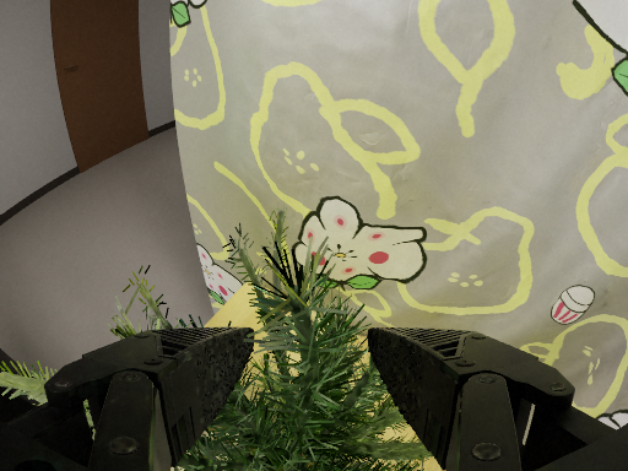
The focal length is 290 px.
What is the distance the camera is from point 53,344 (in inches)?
39.49

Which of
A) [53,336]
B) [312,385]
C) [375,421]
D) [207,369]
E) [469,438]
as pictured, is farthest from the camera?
[53,336]

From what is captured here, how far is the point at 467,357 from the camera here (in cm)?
6.2

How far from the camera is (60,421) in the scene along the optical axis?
0.030 metres

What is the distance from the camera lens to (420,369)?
0.075 m

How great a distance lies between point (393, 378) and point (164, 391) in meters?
0.076

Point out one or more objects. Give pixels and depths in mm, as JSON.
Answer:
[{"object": "small green artificial tree", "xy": [310, 402], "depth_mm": 110}]

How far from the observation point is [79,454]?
1.22 inches

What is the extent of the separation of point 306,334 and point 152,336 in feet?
0.168

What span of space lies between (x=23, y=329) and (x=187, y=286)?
1.064m

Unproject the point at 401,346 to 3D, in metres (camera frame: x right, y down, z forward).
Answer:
(0.029, 0.037, 0.090)

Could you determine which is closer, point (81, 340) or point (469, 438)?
point (469, 438)

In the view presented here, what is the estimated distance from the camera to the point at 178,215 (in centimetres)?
186.4

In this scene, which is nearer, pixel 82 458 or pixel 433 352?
pixel 82 458

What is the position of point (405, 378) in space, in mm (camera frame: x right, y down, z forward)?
(30, 46, 84)

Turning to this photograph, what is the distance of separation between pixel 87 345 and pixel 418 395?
62.19 inches

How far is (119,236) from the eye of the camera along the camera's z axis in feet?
5.386

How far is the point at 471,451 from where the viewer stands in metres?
0.026
